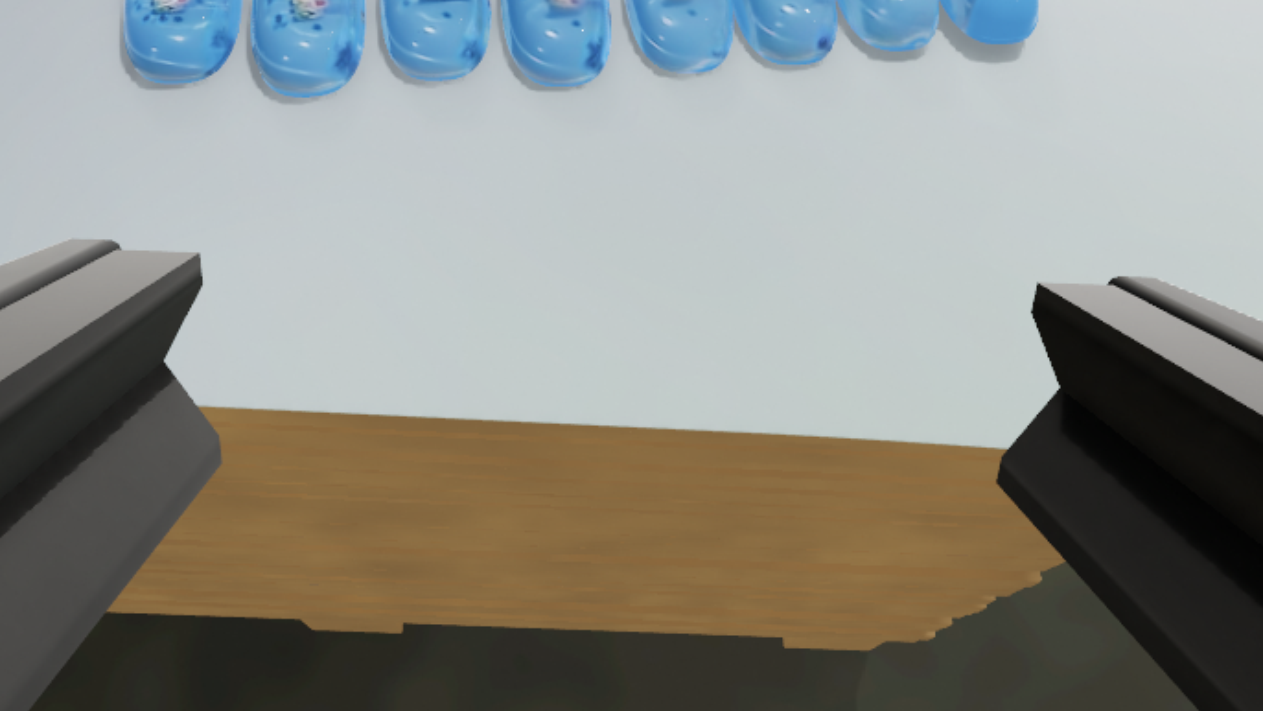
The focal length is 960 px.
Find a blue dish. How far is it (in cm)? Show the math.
Location: (556, 45)
Endpoints: (501, 3), (608, 3)
Size in pixels = 608 - 501 = 107 px
Physical size ≈ 5.9 cm
Distance = focal length · physical size / size in pixels = 960 · 5.9 / 107 = 52.9 cm
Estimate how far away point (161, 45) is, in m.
0.488
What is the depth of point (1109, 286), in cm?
9.3
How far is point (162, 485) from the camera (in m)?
0.084
